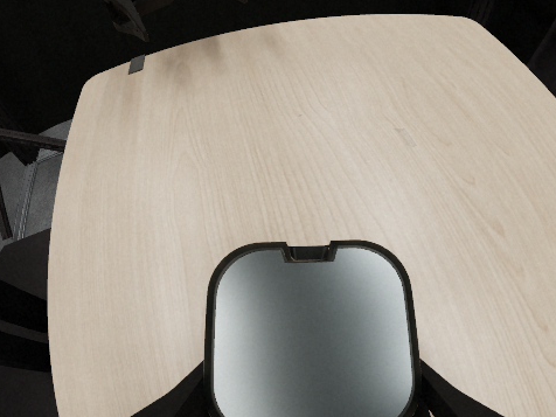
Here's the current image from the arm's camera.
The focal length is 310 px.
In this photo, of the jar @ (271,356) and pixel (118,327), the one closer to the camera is the jar @ (271,356).
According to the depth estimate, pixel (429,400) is 7.8 cm from the camera.
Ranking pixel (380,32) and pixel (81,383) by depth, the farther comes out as pixel (380,32).
